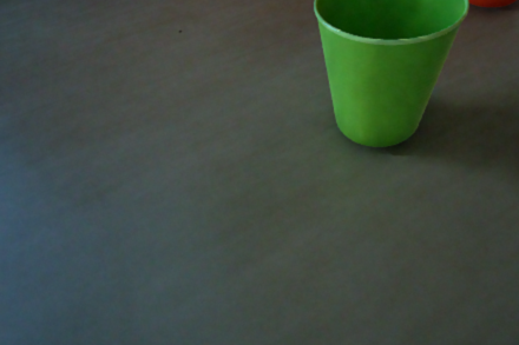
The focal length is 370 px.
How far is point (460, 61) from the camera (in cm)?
28.2
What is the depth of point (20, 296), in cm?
18.9
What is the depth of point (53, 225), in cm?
21.6
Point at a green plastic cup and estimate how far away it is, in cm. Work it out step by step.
Location: (387, 67)
Endpoints: (318, 23), (438, 76)
Span in the image = sqrt((438 - 318)^2 + (76 - 23)^2) = 131 px
Physical span: about 6.7 cm
Distance = focal length * physical span / span in the image = 370 * 6.7 / 131 = 18.9 cm
